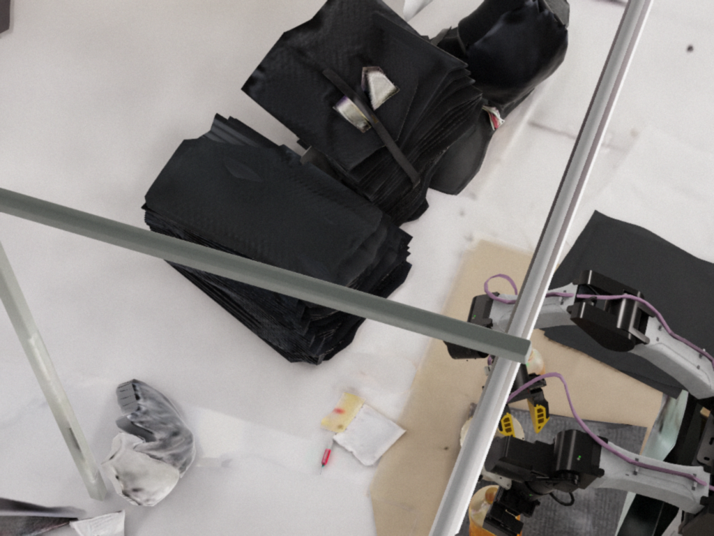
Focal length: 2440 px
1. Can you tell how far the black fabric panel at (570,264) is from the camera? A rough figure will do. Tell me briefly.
Maybe 4.5 metres.
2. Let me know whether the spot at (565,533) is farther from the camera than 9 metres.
Nope.
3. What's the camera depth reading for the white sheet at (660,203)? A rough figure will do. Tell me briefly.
About 4.6 metres from the camera.
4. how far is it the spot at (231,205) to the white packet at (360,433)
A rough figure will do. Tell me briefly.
Best guess: 0.5 metres.
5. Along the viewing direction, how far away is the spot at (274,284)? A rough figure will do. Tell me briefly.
Estimated at 3.3 metres.
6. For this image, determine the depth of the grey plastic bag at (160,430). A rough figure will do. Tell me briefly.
Approximately 4.3 metres.
